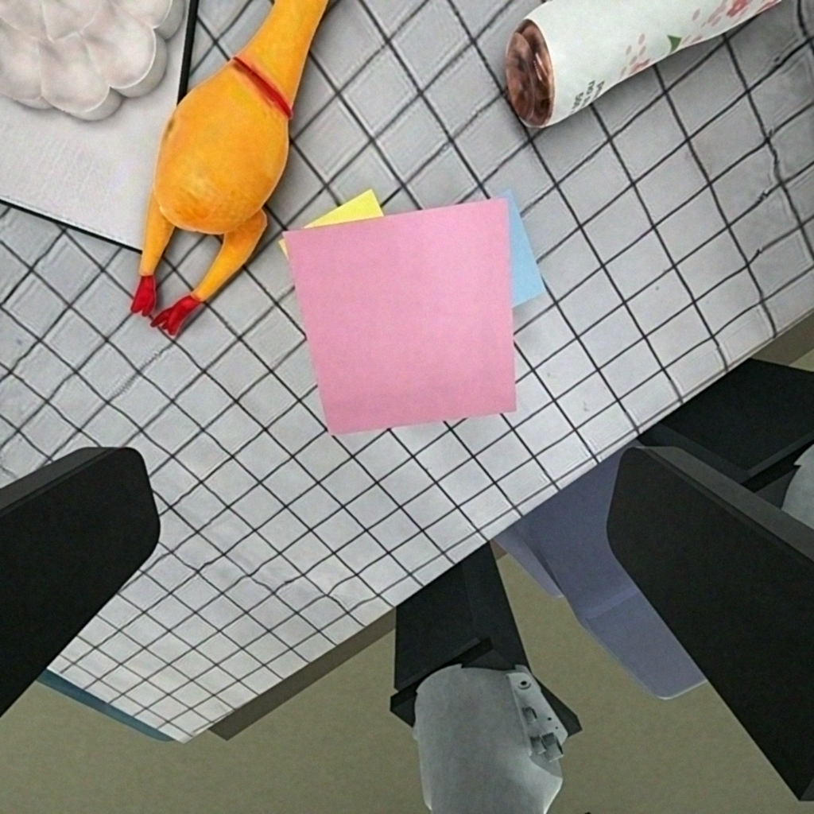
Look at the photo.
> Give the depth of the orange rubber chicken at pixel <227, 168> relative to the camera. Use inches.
9.3 inches
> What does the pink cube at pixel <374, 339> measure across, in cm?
7.0 centimeters
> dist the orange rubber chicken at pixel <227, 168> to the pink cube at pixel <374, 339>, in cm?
20.4 centimeters
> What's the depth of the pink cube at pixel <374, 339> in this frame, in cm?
12.4 centimeters
